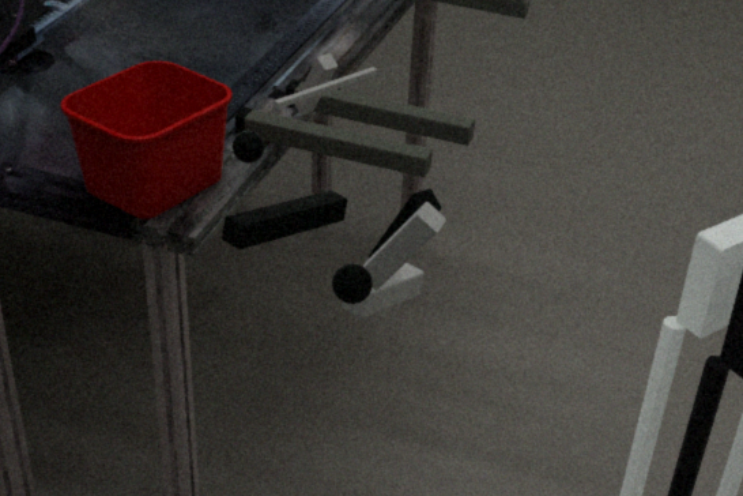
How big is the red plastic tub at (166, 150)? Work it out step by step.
Physical span ≈ 20.1 cm
Edge pixels: (81, 168), (227, 105)
Span in pixels = √((227 - 81)² + (168 - 105)²) = 159 px
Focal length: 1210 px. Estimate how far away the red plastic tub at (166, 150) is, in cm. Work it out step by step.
Distance from the camera = focal length · physical span / span in pixels = 1210 · 20.1 / 159 = 153.0 cm
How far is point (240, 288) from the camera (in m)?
2.719
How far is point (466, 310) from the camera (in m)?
2.713
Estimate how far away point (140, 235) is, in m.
1.538
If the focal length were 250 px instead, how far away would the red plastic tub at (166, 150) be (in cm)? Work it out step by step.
Distance from the camera = focal length · physical span / span in pixels = 250 · 20.1 / 159 = 31.6 cm
